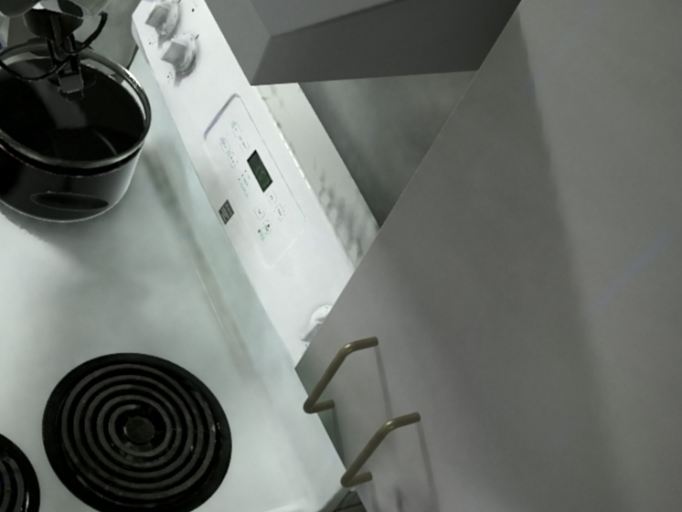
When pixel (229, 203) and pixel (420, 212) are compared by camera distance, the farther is pixel (229, 203).
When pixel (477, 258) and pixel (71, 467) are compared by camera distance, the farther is pixel (71, 467).
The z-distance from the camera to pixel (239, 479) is 1.45m.
